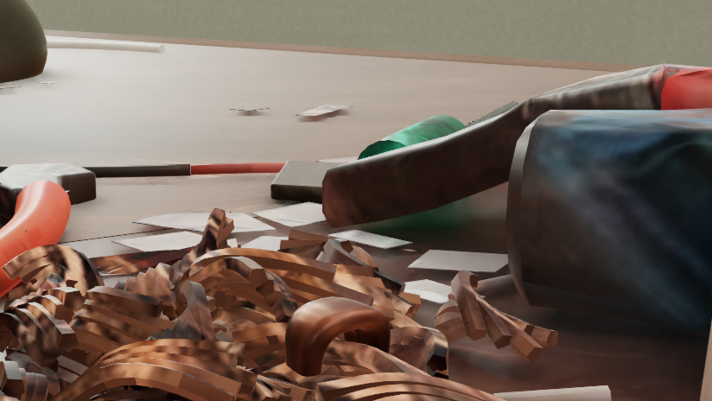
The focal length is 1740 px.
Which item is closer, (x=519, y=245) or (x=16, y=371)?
(x=16, y=371)

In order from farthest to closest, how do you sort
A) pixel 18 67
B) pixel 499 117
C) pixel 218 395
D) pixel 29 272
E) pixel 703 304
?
pixel 18 67
pixel 499 117
pixel 29 272
pixel 703 304
pixel 218 395

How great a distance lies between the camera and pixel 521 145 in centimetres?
31.0

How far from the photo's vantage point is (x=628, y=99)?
341 mm

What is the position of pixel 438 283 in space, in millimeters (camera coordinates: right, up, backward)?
(16, -16, -340)

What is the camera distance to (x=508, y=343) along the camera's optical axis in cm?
28.0

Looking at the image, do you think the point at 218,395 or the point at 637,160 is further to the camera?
the point at 637,160

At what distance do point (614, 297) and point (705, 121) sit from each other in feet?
0.11

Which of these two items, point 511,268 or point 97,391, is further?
point 511,268

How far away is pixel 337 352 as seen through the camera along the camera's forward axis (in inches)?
10.00

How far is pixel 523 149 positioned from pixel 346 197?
0.10 meters

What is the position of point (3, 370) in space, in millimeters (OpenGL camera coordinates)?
(-50, -24, -248)

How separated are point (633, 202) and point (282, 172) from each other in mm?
184

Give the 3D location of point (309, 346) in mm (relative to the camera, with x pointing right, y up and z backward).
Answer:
(-7, -21, -250)

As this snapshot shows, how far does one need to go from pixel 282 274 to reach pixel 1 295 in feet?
0.22

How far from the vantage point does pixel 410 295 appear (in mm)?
315

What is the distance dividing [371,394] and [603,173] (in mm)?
86

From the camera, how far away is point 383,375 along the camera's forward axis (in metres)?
0.23

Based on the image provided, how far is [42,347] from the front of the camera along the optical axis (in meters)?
0.27

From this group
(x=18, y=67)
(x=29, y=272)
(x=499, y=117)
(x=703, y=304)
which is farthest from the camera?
(x=18, y=67)

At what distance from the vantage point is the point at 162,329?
274mm

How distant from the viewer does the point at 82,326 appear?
0.909 ft
